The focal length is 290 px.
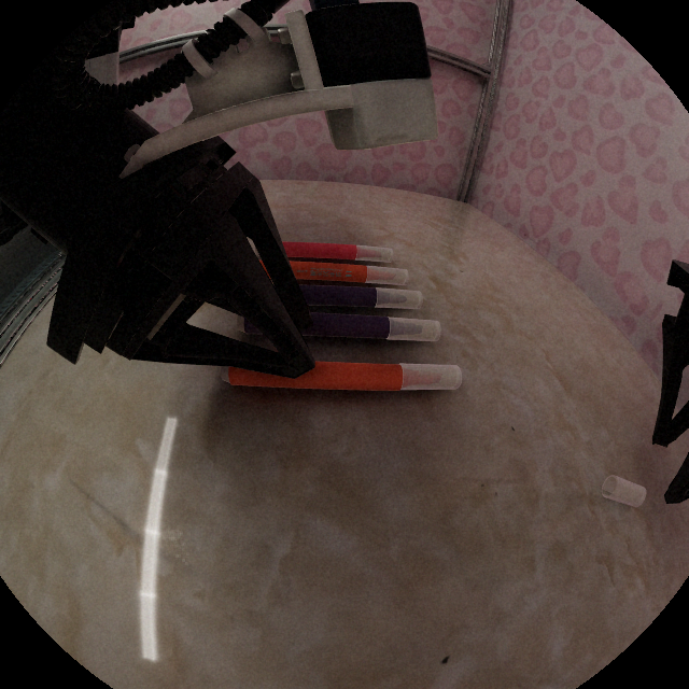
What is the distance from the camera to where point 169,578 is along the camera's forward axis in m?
0.071

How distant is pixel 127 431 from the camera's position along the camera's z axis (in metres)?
0.116

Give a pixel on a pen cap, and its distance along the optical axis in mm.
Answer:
(365, 255), 268 mm

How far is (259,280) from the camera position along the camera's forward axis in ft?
0.290

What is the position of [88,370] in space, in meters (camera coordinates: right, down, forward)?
(-0.172, 0.018, 0.137)

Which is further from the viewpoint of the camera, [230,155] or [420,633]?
[230,155]

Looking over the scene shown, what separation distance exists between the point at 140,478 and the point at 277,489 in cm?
6.8

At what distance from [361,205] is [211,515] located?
47.0cm

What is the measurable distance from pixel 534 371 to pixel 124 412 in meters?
0.276

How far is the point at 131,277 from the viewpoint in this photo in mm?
82

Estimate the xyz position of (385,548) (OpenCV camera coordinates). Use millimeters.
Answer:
(17, 84, 96)

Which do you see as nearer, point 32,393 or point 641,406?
point 32,393

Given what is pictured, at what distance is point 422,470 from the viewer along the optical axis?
0.409ft

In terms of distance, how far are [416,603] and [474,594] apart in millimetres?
27

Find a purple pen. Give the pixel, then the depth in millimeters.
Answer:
(327, 294), 201 millimeters

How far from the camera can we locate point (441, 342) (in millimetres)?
197

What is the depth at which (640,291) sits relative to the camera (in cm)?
25.3

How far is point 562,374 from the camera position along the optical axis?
0.187m

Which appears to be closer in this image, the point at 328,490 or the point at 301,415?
the point at 328,490
